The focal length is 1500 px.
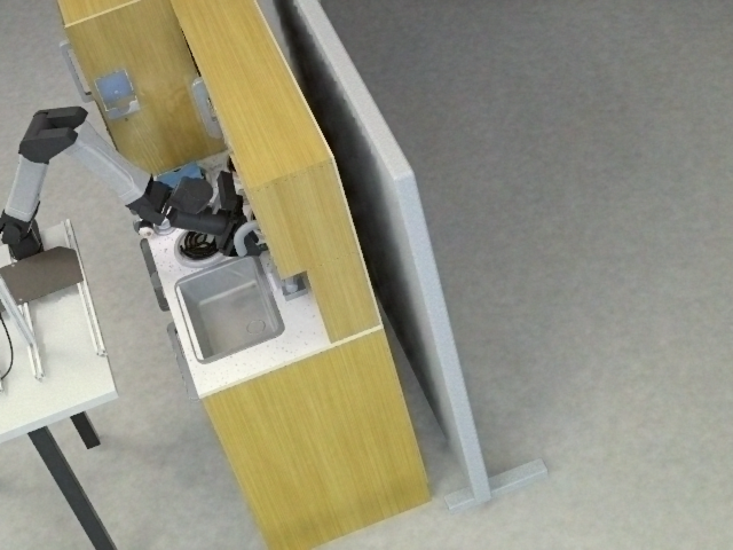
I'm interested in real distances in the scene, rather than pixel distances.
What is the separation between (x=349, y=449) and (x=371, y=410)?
0.12 metres

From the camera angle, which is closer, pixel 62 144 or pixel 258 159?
pixel 258 159

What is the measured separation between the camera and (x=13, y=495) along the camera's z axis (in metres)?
3.66

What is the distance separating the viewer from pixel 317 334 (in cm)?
298.8

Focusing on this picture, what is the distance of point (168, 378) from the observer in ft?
12.53

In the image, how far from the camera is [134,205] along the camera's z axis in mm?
3024

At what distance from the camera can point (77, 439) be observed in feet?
12.27

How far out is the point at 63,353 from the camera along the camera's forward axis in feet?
9.93

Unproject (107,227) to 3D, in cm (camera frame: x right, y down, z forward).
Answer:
(-73.8, -13.5, 427.3)

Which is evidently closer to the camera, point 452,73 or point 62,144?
point 62,144

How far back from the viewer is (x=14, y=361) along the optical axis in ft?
9.97

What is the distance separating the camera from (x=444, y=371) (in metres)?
3.00

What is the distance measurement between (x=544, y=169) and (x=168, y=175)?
1.16 m

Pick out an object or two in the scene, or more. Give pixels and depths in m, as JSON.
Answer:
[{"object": "freezer door", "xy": [85, 95], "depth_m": 3.294}, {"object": "tap spout", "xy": [238, 238], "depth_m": 2.971}]

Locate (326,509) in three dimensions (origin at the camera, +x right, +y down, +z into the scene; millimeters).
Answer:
(-87, 515, 3299)

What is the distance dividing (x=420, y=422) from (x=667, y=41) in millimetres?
1484

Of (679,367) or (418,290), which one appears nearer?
(418,290)

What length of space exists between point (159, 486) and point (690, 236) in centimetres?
145.9
